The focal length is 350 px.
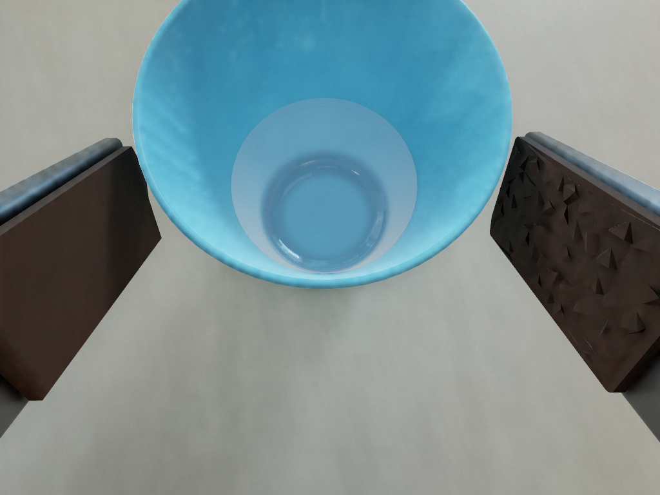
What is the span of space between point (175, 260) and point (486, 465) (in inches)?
5.79

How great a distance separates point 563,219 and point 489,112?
28 millimetres

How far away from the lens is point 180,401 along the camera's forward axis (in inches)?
5.37

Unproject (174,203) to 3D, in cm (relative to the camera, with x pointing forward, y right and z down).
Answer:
(6.8, -3.0, -0.8)

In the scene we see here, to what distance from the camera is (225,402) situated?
0.448 feet

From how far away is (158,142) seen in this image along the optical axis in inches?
2.89

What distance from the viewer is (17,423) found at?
0.134m

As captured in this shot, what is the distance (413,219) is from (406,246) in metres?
0.022

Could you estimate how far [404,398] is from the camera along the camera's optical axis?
0.451 feet

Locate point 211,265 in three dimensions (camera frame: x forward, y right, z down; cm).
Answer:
(14.7, -5.0, 0.8)

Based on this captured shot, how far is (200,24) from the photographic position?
0.079m

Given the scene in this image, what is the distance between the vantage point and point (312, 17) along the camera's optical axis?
0.091 meters

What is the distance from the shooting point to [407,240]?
0.096 meters

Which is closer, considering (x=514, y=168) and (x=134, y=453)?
(x=514, y=168)

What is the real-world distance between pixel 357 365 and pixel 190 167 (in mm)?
97

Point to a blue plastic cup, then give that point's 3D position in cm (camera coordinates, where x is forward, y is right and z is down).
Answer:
[377,107], at (11.5, 1.5, -4.6)

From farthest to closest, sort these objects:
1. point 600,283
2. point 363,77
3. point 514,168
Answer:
point 363,77 → point 514,168 → point 600,283

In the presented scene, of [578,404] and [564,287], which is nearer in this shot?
[564,287]
